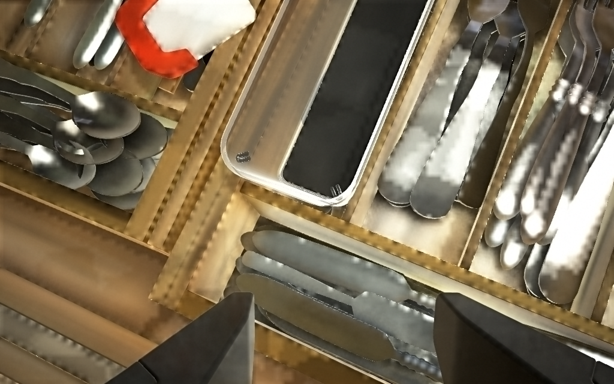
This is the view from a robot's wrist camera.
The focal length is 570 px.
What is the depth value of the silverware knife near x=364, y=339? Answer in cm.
about 31.3cm
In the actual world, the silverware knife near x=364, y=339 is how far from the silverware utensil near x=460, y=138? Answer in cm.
about 13.2cm
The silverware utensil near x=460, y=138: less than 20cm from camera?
no
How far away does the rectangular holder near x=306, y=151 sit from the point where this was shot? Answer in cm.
about 34.8cm
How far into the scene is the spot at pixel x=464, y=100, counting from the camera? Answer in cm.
about 35.5cm
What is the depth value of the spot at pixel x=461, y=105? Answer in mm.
about 347mm
